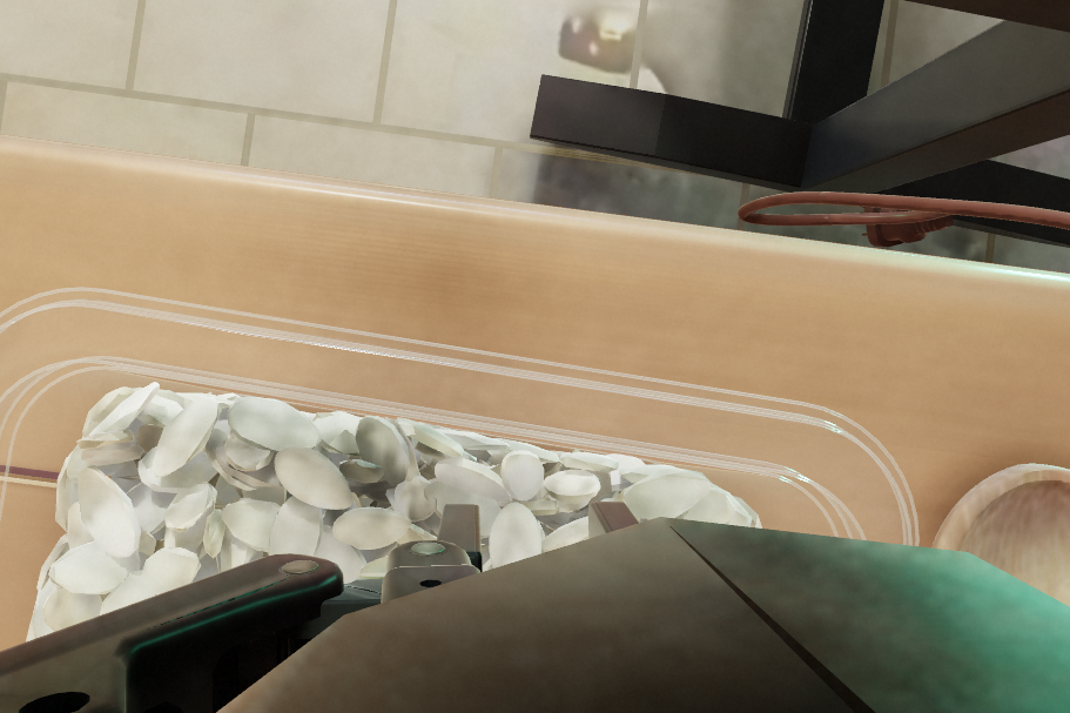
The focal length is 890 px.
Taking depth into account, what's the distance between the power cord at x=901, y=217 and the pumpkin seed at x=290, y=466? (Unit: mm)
365 millimetres
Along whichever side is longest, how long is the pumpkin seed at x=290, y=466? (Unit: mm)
18 millimetres
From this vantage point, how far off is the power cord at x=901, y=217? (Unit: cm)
43.7 centimetres
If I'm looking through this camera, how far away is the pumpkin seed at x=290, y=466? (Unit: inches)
7.0 inches
